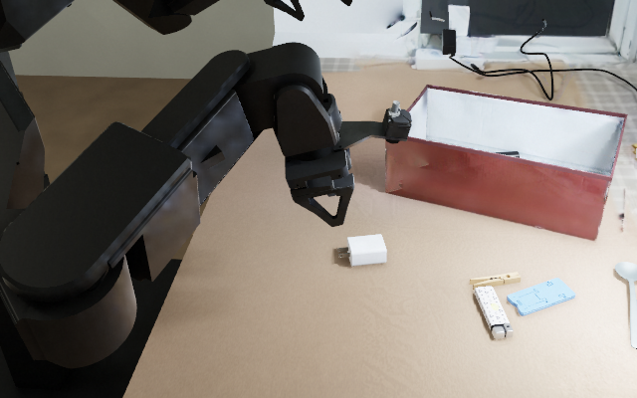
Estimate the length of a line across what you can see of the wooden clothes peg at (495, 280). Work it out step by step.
True size ≈ 6.2 cm
Edges: (471, 284), (520, 276)
Apparent size = sqrt((520 - 471)^2 + (284 - 276)^2) = 50 px
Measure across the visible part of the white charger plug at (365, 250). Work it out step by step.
True size ≈ 5.2 cm
Edges: (347, 252), (386, 248)
Apparent size = sqrt((386 - 347)^2 + (252 - 248)^2) = 39 px
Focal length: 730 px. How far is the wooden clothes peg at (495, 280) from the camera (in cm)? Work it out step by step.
Depth = focal length * true size / apparent size = 730 * 6.2 / 50 = 90.5 cm
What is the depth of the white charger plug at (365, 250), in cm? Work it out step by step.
Depth = focal length * true size / apparent size = 730 * 5.2 / 39 = 97.3 cm
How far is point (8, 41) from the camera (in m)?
0.842
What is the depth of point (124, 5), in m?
1.289
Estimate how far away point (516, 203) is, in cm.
101.5
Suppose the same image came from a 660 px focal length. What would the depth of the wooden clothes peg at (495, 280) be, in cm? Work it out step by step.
Depth = focal length * true size / apparent size = 660 * 6.2 / 50 = 81.8 cm
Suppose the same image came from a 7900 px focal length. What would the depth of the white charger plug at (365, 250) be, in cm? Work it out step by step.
Depth = focal length * true size / apparent size = 7900 * 5.2 / 39 = 1053.3 cm
